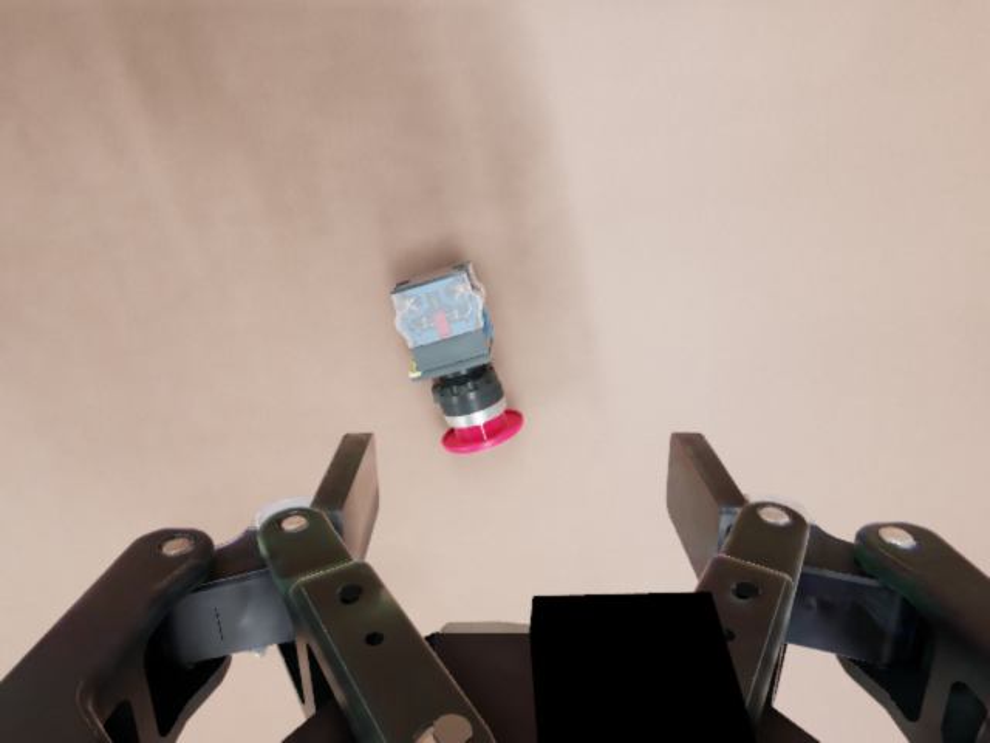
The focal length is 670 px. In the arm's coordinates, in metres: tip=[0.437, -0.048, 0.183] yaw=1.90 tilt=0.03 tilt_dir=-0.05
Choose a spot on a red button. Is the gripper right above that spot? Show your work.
Red button: at (458, 328)
Where the gripper would land: (515, 305)
Offset right in the picture: about -0.024 m
Offset up in the picture: about -0.001 m
Picture right, in the arm's axes = (cos(yaw), sin(yaw)) = (cos(1.90), sin(1.90)) = (-0.323, 0.946)
Picture up, in the arm's axes = (-sin(yaw), cos(yaw)) = (-0.946, -0.323)
Move = offset right * picture right + offset up * picture up = -0.024 * (-0.323, 0.946) + (-0.001) * (-0.946, -0.323) = (0.009, -0.022) m
Goal = tip + move = (0.437, -0.048) + (0.009, -0.022) = (0.446, -0.070) m
Length of the move = sqrt(0.009^2 + (-0.022)^2) = 0.024 m
Lined up (within 0.02 m)? 0.024 >= 0.02, so no
